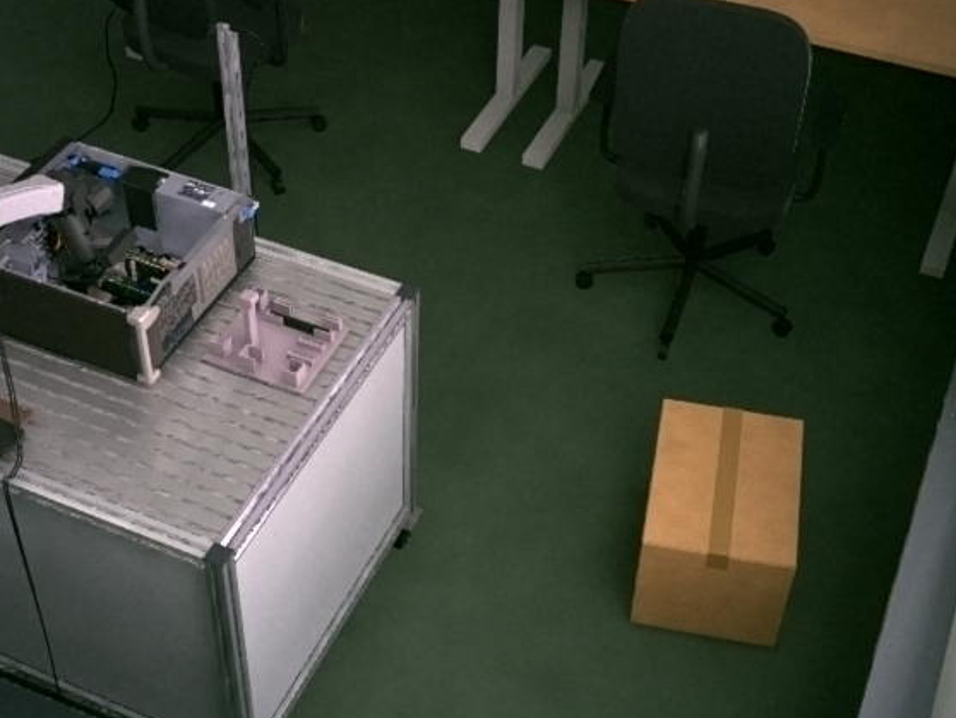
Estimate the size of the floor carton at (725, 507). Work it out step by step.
Real size ~ 54.5 cm
Edges: (706, 635), (740, 409)
Size in pixels = sqrt((740 - 706)**2 + (635 - 409)**2) = 229 px
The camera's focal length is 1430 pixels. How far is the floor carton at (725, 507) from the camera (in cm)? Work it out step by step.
Depth = focal length * real size / size in pixels = 1430 * 54.5 / 229 = 340.3 cm
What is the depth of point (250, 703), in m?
2.822
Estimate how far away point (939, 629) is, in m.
2.276
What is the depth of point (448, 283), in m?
4.256
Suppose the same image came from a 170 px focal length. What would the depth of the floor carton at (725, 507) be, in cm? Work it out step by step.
Depth = focal length * real size / size in pixels = 170 * 54.5 / 229 = 40.5 cm
